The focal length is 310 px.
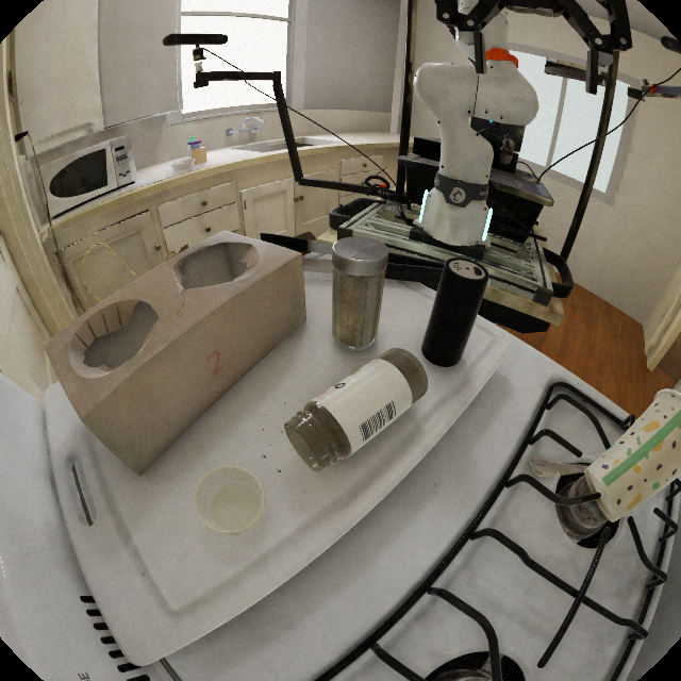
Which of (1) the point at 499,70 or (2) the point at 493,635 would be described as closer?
(2) the point at 493,635

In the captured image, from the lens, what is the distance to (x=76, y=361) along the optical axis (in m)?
0.17

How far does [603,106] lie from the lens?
422 mm

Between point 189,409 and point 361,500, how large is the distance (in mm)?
141

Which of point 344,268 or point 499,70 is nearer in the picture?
point 344,268

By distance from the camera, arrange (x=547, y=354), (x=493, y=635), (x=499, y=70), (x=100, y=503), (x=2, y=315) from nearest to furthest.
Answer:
(x=493, y=635) → (x=100, y=503) → (x=499, y=70) → (x=2, y=315) → (x=547, y=354)

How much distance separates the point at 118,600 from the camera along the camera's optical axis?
0.11 m

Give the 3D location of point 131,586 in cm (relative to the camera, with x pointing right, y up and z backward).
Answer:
(-13.4, -15.8, -12.3)

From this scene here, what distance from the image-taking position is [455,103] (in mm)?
435

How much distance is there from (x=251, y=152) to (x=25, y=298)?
1407 mm

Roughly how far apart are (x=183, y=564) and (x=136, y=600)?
46 millimetres

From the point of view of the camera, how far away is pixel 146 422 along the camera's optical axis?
0.582ft

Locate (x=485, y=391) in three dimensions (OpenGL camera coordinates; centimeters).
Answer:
(15.5, -5.4, -30.4)

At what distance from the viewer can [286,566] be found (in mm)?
151

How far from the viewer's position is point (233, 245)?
30.7 centimetres

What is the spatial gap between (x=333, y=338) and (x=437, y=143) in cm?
80.4

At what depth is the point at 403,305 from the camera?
0.34 metres
